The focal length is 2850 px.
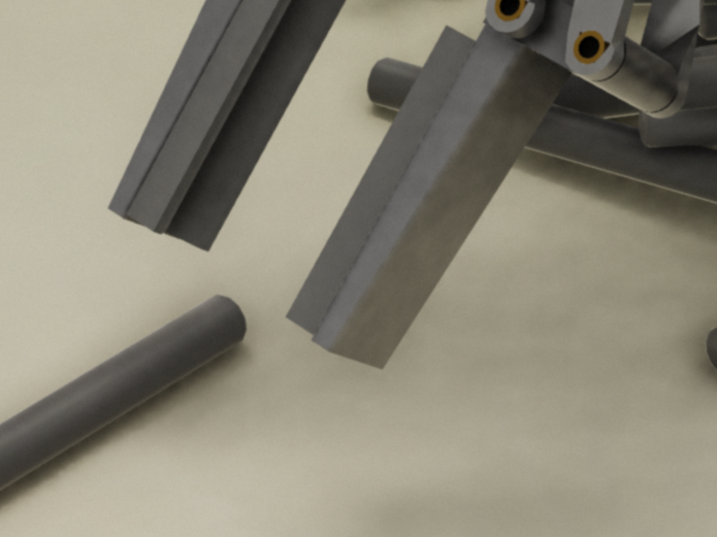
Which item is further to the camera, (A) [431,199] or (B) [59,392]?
(B) [59,392]

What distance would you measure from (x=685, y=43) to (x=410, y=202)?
0.190ft

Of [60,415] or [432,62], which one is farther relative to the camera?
[60,415]

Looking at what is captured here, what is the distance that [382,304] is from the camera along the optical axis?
0.519 metres

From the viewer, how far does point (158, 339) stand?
1.860ft

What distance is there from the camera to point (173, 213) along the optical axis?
54.6 cm

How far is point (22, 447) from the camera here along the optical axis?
0.543 metres

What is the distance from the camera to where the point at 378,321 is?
20.51 inches

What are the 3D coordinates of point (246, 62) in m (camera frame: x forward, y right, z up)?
(0.537, -0.021, 0.039)

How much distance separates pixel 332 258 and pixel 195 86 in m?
0.048

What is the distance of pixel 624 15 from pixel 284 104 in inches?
3.36

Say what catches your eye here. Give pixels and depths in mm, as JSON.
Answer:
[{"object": "dark grey rod", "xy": [76, 400], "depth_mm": 553}]

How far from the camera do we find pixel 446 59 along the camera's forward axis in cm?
51.4

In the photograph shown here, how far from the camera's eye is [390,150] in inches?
20.33

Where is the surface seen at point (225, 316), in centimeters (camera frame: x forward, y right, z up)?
(57.5, -2.7, -1.0)

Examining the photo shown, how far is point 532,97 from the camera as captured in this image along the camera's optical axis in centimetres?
51.8

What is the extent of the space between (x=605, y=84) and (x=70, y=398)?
127 millimetres
